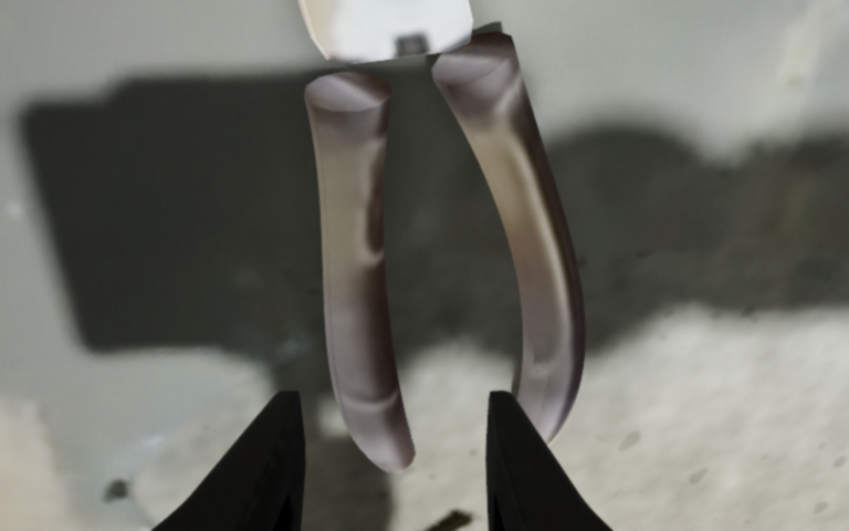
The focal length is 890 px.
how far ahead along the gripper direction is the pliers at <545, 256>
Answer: 7.5 cm.
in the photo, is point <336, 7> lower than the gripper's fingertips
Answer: No.
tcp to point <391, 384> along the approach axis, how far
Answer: 7.1 cm.
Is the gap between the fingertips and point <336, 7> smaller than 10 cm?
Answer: Yes.
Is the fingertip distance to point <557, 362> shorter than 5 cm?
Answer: No.
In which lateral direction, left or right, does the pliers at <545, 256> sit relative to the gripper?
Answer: Right.
